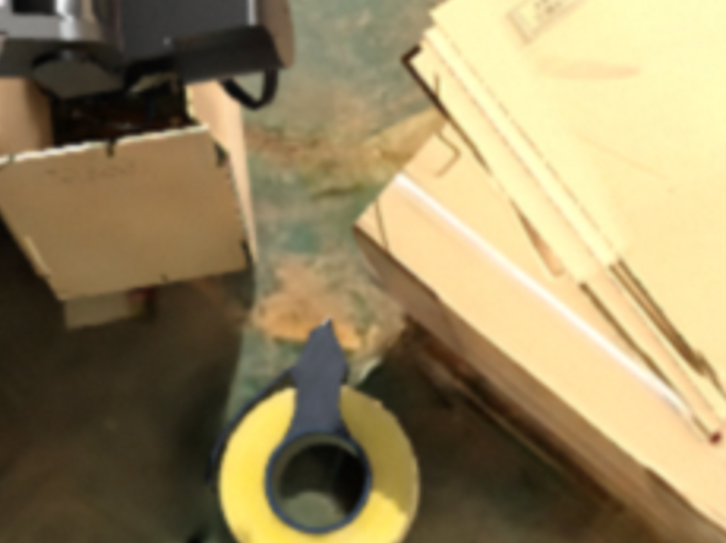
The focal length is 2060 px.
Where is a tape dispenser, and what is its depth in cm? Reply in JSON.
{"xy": [389, 497], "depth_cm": 151.6}
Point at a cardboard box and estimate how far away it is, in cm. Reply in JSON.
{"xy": [83, 190], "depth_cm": 134.3}
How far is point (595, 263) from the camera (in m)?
1.364
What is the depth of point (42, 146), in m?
1.548
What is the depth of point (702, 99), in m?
1.380
